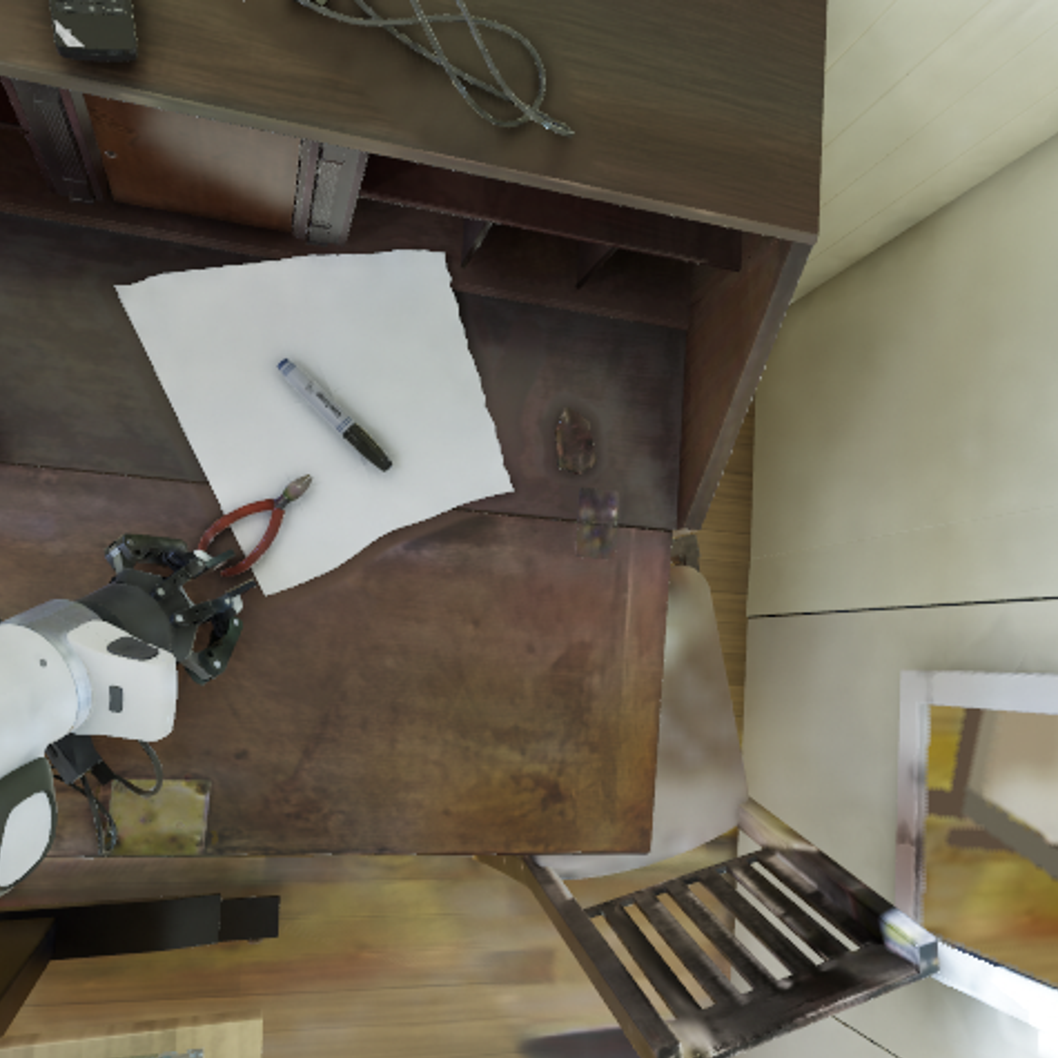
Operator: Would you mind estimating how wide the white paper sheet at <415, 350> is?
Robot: 27.6 cm
